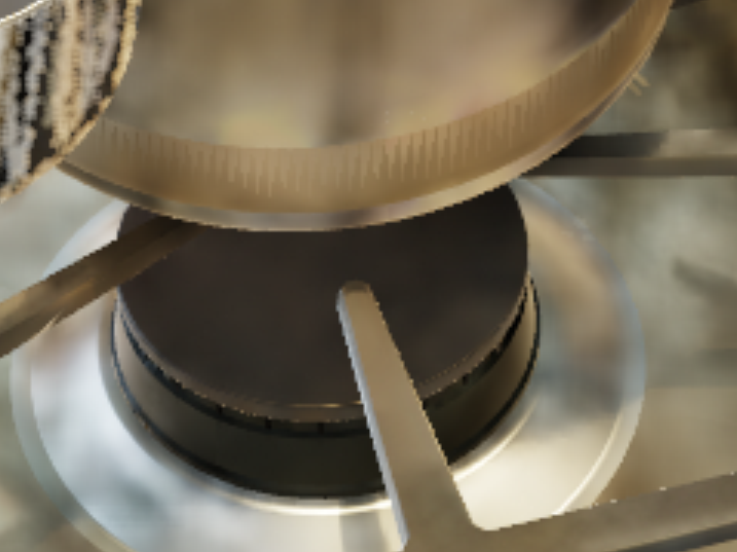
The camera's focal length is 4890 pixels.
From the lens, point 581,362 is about 41.6 inches away.
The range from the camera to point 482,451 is 40.8 inches.
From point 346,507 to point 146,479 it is 1.7 inches.
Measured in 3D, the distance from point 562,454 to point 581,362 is 1.0 inches.
